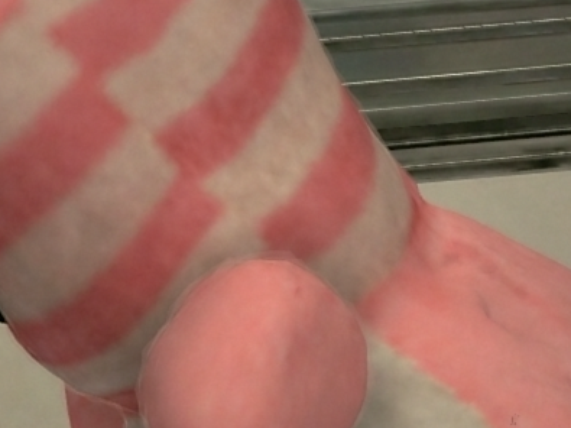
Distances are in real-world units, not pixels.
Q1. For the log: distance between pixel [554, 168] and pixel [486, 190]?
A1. Around 0.040 metres, point to point.

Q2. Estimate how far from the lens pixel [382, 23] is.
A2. It's roughly 0.762 metres from the lens.

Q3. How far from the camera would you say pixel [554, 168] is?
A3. About 0.712 metres from the camera.

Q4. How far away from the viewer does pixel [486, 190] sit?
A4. Around 0.688 metres.

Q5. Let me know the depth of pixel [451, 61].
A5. Around 0.742 metres.

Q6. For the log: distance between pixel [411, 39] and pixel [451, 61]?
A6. Roughly 0.029 metres in a straight line.

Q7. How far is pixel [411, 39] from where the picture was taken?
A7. About 0.764 metres from the camera.

